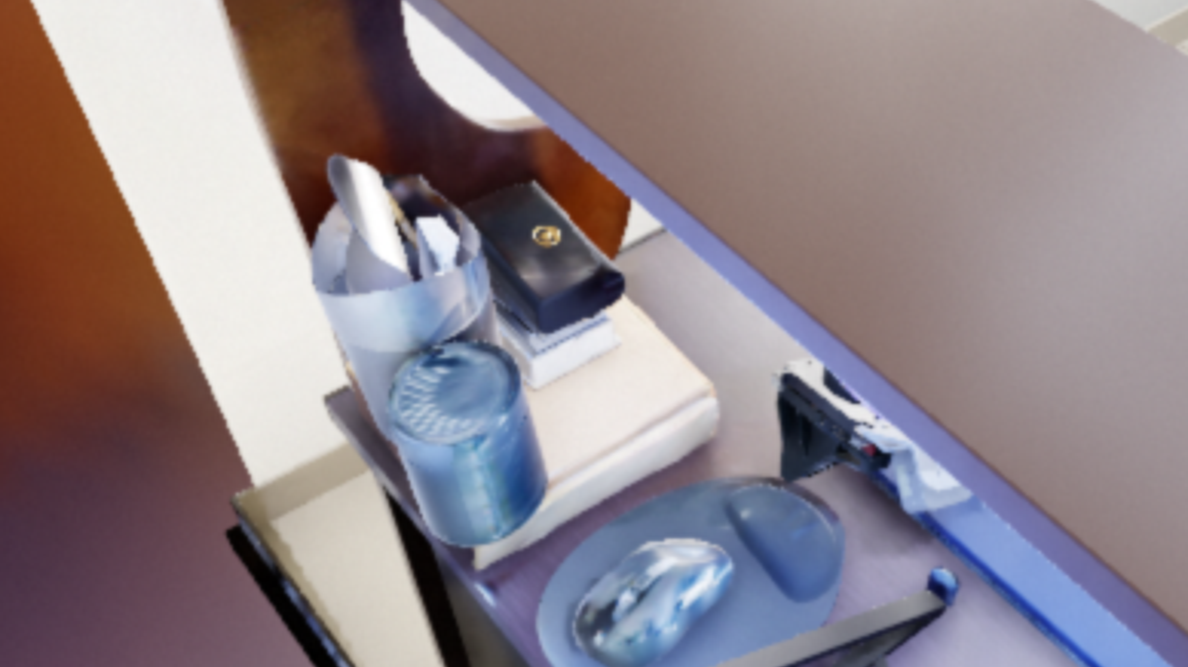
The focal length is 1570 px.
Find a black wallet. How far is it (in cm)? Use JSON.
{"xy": [503, 221], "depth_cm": 118.1}
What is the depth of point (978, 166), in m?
0.602
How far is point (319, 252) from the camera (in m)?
1.086
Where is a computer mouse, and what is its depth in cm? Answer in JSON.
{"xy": [632, 634], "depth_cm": 105.9}
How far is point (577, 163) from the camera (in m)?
1.238
